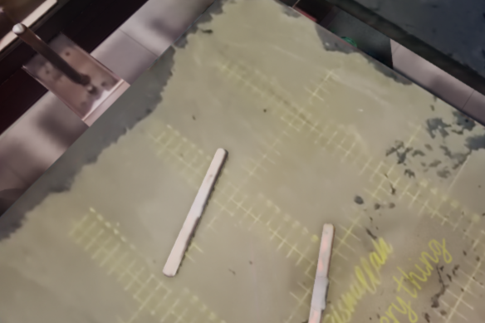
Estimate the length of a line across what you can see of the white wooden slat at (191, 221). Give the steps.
Real size ≈ 12.3 cm
Edges: (167, 276), (224, 149)
Size in pixels = √((224 − 167)² + (276 − 149)²) = 139 px
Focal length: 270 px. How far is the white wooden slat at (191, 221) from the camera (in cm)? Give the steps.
Distance from the camera = focal length × real size ÷ size in pixels = 270 × 12.3 ÷ 139 = 23.9 cm
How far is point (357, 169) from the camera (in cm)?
25.3
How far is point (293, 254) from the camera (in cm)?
23.5
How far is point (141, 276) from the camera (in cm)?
23.2
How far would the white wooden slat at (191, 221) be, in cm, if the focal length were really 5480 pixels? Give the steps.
Distance from the camera = focal length × real size ÷ size in pixels = 5480 × 12.3 ÷ 139 = 484.9 cm
